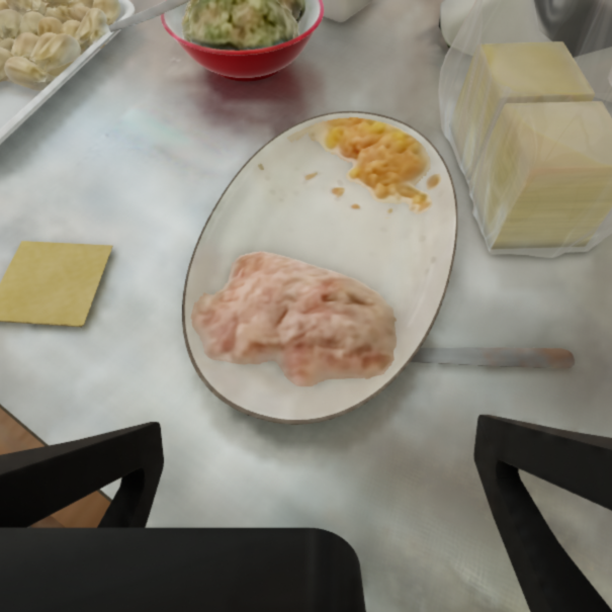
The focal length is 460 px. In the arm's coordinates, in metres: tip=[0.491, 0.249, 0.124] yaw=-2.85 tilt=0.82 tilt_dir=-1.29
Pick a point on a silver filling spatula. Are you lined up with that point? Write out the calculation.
Silver filling spatula: pixel (430, 354)
Where the gripper would land, going straight down: (313, 524)
Error right in the image ~ 0.088 m
Error up in the image ~ 0.117 m
Image right, in the arm's axes = (cos(yaw), sin(yaw)) = (cos(-2.85), sin(-2.85)) = (-0.958, -0.287)
Image up, in the arm's axes = (-sin(yaw), cos(yaw)) = (0.287, -0.958)
Move = error right * image right + error up * image up = 0.088 * (-0.958, -0.287) + 0.117 * (0.287, -0.958) = (-0.051, -0.137) m
Goal = tip + move = (0.491, 0.249) + (-0.051, -0.137) = (0.440, 0.112) m
Length of the move = sqrt((-0.051)**2 + (-0.137)**2) = 0.146 m
Lined up (within 0.02 m)? 0.146 >= 0.02, so no
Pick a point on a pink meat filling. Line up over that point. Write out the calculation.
Pink meat filling: pixel (262, 296)
Where the gripper would land, going straight down: (313, 524)
Error right in the image ~ -0.036 m
Error up in the image ~ 0.150 m
Image right, in the arm's axes = (cos(yaw), sin(yaw)) = (cos(-2.85), sin(-2.85)) = (-0.958, -0.287)
Image up, in the arm's axes = (-sin(yaw), cos(yaw)) = (0.287, -0.958)
Move = error right * image right + error up * image up = -0.036 * (-0.958, -0.287) + 0.150 * (0.287, -0.958) = (0.078, -0.133) m
Goal = tip + move = (0.491, 0.249) + (0.078, -0.133) = (0.569, 0.116) m
Length of the move = sqrt(0.078**2 + (-0.133)**2) = 0.154 m
Lined up already (within 0.02 m)? 0.154 >= 0.02, so no
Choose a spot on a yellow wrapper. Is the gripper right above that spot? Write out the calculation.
Yellow wrapper: pixel (21, 294)
Where the gripper would land, going straight down: (313, 524)
Error right in the image ~ -0.232 m
Error up in the image ~ 0.169 m
Image right, in the arm's axes = (cos(yaw), sin(yaw)) = (cos(-2.85), sin(-2.85)) = (-0.958, -0.287)
Image up, in the arm's axes = (-sin(yaw), cos(yaw)) = (0.287, -0.958)
Move = error right * image right + error up * image up = -0.232 * (-0.958, -0.287) + 0.169 * (0.287, -0.958) = (0.271, -0.095) m
Goal = tip + move = (0.491, 0.249) + (0.271, -0.095) = (0.762, 0.154) m
Length of the move = sqrt(0.271**2 + (-0.095)**2) = 0.287 m
Lined up (within 0.02 m)? 0.287 >= 0.02, so no
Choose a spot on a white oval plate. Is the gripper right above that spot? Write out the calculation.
White oval plate: pixel (407, 249)
Where the gripper would land, going straight down: (313, 524)
Error right in the image ~ 0.080 m
Error up in the image ~ 0.210 m
Image right, in the arm's axes = (cos(yaw), sin(yaw)) = (cos(-2.85), sin(-2.85)) = (-0.958, -0.287)
Image up, in the arm's axes = (-sin(yaw), cos(yaw)) = (0.287, -0.958)
Move = error right * image right + error up * image up = 0.080 * (-0.958, -0.287) + 0.210 * (0.287, -0.958) = (-0.016, -0.224) m
Goal = tip + move = (0.491, 0.249) + (-0.016, -0.224) = (0.475, 0.025) m
Length of the move = sqrt((-0.016)**2 + (-0.224)**2) = 0.225 m
Lined up (within 0.02 m)? 0.225 >= 0.02, so no
